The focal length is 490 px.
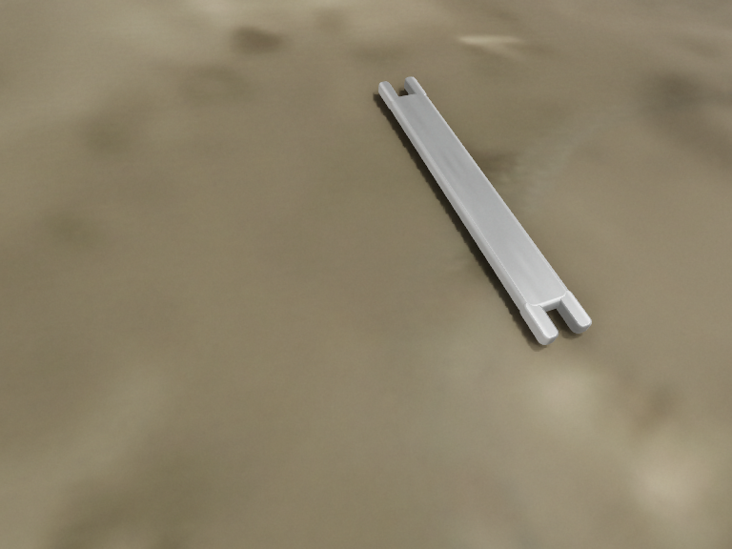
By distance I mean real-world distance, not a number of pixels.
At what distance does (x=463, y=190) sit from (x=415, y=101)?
0.039 m

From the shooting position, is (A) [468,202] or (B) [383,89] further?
(B) [383,89]

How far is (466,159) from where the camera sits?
0.134 metres

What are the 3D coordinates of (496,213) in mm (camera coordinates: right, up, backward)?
(32, 15, -122)

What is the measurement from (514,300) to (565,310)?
1.1cm

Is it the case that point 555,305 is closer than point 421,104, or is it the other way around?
point 555,305

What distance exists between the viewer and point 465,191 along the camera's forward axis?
0.127m

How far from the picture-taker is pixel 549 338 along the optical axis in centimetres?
10.2

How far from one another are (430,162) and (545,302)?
0.163 ft

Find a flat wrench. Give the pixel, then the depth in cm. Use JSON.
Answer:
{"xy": [506, 235], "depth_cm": 11.8}

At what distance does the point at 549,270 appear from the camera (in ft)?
0.370

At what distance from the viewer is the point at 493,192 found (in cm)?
12.7

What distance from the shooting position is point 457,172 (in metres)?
0.130

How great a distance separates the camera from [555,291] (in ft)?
0.358

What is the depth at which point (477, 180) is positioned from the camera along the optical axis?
0.423 ft

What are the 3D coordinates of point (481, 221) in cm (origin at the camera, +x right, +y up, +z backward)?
(2.8, 1.3, -12.1)
